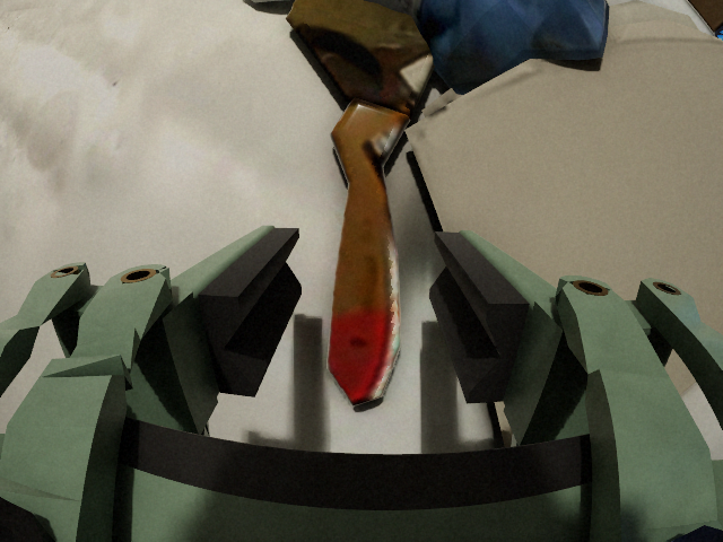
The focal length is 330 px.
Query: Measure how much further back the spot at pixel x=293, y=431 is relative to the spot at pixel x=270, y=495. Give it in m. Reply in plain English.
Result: Around 0.120 m deeper.
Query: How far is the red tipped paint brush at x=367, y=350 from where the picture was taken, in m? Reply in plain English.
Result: 0.127 m, roughly.
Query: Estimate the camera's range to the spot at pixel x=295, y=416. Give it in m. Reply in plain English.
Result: The depth is 0.139 m.
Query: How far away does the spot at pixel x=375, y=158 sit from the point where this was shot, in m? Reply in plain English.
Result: It's roughly 0.127 m from the lens.
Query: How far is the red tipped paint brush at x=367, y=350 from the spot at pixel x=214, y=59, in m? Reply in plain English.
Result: Approximately 0.162 m.
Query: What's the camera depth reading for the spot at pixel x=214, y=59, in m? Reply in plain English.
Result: Roughly 0.138 m from the viewpoint.
